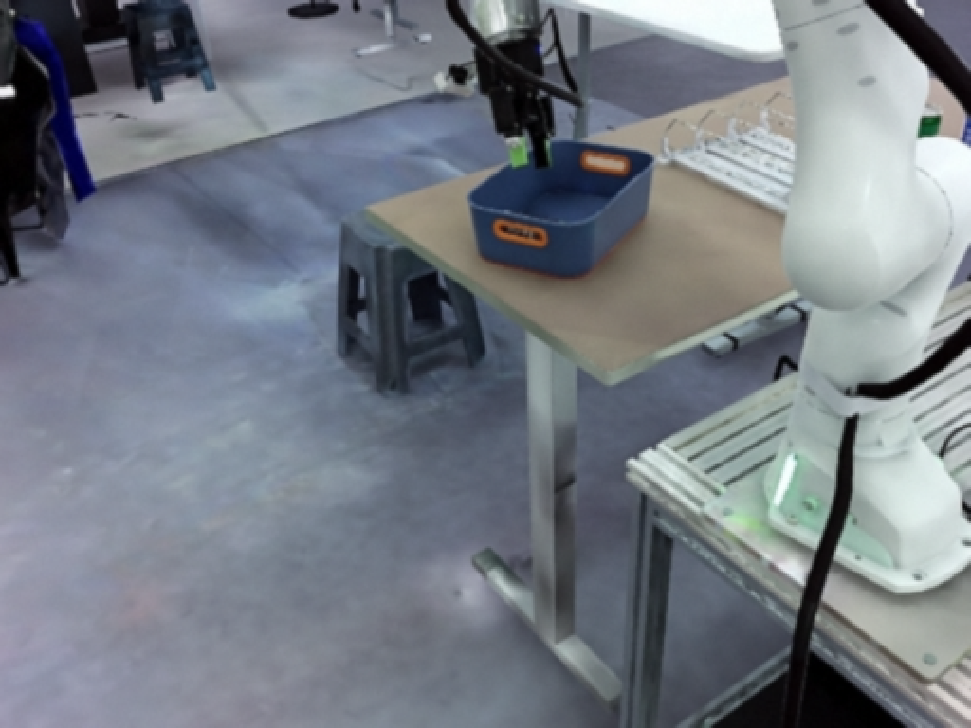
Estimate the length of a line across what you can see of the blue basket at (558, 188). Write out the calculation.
True size ≈ 26.6 cm
Edges: (468, 194), (642, 220)
Size in pixels = √((642 − 468)² + (220 − 194)²) = 176 px
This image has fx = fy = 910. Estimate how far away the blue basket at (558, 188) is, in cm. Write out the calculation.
Depth = focal length × true size ÷ size in pixels = 910 × 26.6 ÷ 176 = 137.5 cm
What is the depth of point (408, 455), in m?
2.352
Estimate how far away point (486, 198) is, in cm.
132.1
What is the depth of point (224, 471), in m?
2.338
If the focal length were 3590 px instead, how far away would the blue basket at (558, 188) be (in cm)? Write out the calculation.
Depth = focal length × true size ÷ size in pixels = 3590 × 26.6 ÷ 176 = 542.6 cm
